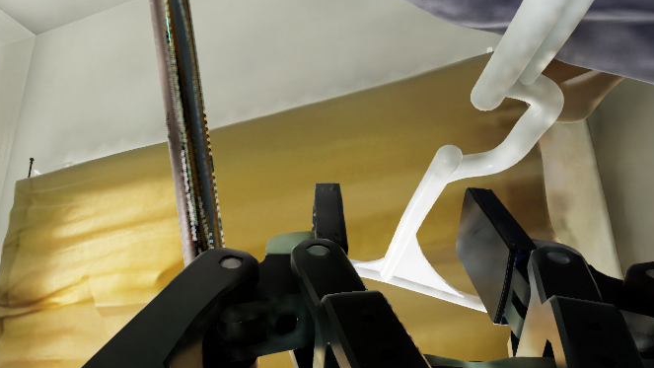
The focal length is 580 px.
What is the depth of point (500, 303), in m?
0.137
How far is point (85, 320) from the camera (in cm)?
161.7
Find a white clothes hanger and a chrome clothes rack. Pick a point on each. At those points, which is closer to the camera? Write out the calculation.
White clothes hanger: pixel (406, 263), depth ≈ 22.6 cm
Chrome clothes rack: pixel (169, 30), depth ≈ 27.6 cm
Compare the depths: 22.6 < 27.6
Answer: white clothes hanger
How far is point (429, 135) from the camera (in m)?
1.384
